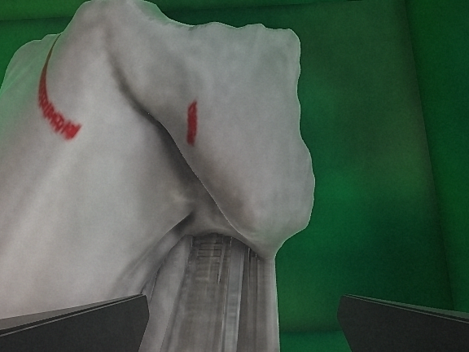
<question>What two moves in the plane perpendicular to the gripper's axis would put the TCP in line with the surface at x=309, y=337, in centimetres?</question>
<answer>4.8 to the right; 8.2 down</answer>
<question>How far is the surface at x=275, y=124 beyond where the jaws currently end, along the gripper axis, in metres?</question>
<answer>0.064</answer>
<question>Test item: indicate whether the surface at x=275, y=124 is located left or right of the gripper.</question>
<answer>right</answer>
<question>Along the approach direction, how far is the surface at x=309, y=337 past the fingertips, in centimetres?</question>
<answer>4.5</answer>
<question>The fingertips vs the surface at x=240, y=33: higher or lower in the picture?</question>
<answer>lower</answer>
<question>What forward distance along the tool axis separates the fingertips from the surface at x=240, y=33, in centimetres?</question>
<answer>11.5</answer>
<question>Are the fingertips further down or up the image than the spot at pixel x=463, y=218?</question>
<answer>down</answer>
